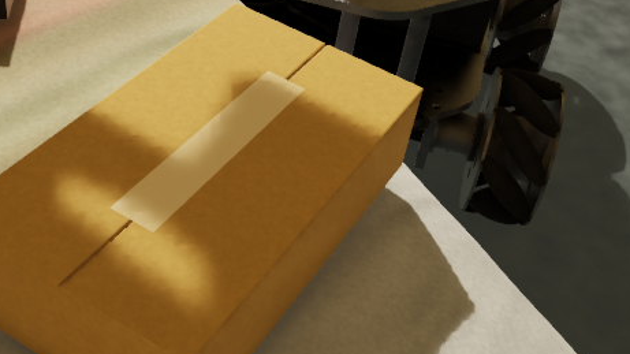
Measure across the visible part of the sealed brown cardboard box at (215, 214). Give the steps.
Actual size ≈ 12.7 cm
Edges: (85, 112), (305, 286)
Apparent size = √((305 - 85)² + (286 - 112)²) = 280 px
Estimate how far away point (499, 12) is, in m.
1.234
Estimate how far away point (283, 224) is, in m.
0.374
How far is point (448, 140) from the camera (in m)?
1.061
